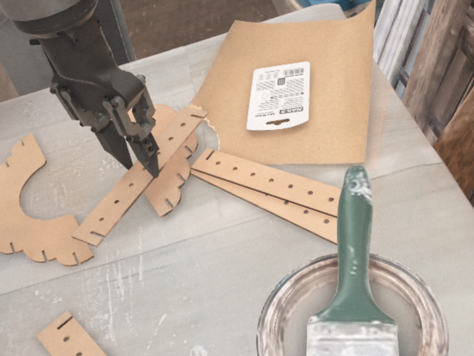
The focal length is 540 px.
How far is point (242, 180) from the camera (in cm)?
58.0
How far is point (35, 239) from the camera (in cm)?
58.6
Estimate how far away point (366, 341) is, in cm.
28.6
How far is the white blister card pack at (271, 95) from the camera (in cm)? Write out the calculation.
Real span ≈ 7.4 cm
Edges: (250, 95), (309, 96)
Apparent span = √((309 - 250)² + (96 - 95)²) = 59 px
Depth = focal length · real span / apparent span = 540 · 7.4 / 59 = 67.7 cm
